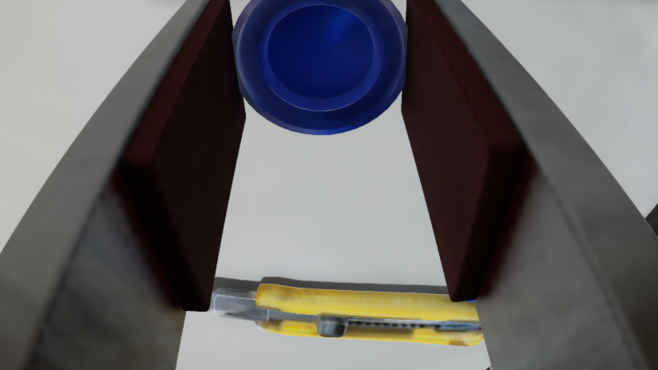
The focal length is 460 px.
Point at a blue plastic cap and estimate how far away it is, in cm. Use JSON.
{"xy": [350, 73], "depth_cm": 7.9}
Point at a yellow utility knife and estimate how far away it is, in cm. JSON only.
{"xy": [297, 306], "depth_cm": 21.0}
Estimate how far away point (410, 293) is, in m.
0.224
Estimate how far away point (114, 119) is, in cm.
4.0
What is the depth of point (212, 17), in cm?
6.2
